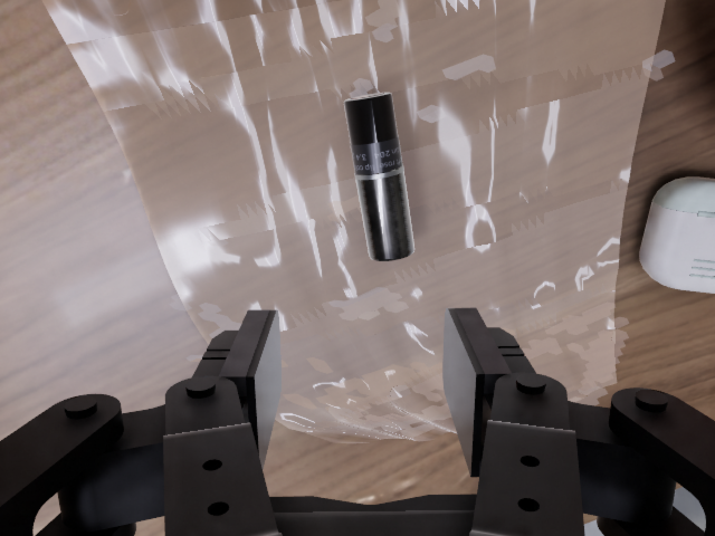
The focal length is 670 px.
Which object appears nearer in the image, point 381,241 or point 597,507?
point 597,507

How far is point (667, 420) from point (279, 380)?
8.6 centimetres

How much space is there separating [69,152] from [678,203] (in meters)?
0.234

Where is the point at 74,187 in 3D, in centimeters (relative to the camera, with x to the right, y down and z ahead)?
(-11.2, -3.2, 26.6)

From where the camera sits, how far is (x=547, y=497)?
0.260 feet

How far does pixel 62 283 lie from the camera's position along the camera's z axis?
0.912 ft

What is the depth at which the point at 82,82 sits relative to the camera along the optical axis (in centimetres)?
25.4

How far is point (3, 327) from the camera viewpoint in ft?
0.931

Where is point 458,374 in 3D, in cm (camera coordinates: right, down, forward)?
(2.1, 2.2, 14.1)

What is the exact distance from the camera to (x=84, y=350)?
287mm

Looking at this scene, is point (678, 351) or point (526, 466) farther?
point (678, 351)

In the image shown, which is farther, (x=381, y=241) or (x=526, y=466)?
(x=381, y=241)

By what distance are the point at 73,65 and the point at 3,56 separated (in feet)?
0.084

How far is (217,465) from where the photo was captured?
0.087 metres

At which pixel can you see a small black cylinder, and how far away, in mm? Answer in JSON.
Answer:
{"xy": [380, 163], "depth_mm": 244}

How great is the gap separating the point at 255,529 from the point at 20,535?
0.124ft

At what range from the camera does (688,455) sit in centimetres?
9.6

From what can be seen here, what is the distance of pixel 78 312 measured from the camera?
0.282 m
